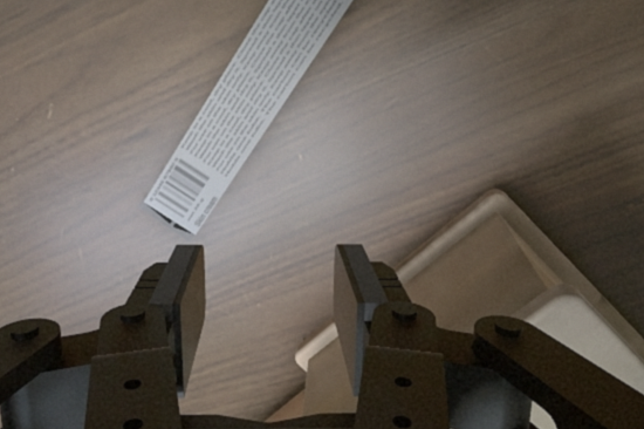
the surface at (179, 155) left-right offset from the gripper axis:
Left: 4.4 centimetres.
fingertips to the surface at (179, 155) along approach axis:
14.1 centimetres.
